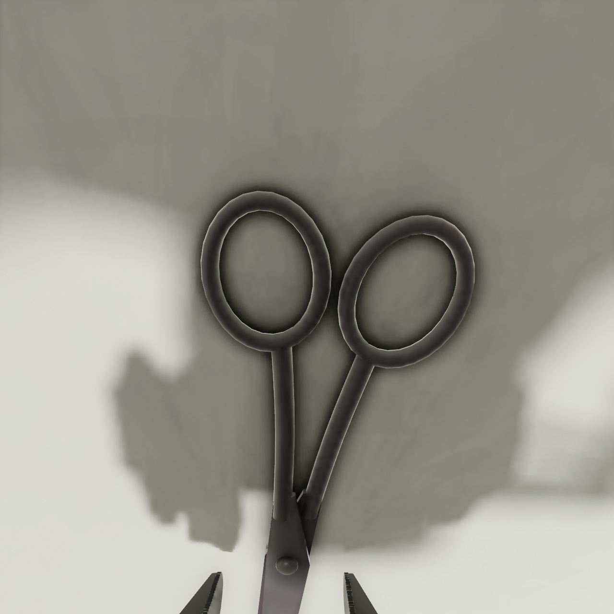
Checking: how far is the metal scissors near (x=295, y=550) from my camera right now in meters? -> approximately 0.139 m
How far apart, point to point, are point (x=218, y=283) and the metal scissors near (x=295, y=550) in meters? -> approximately 0.075 m
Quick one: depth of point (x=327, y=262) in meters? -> approximately 0.109 m
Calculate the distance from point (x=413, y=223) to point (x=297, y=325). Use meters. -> approximately 0.032 m
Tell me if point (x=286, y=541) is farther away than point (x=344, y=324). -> yes
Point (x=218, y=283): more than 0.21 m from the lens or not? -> no
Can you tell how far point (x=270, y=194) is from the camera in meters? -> approximately 0.104 m
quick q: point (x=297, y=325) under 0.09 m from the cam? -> no
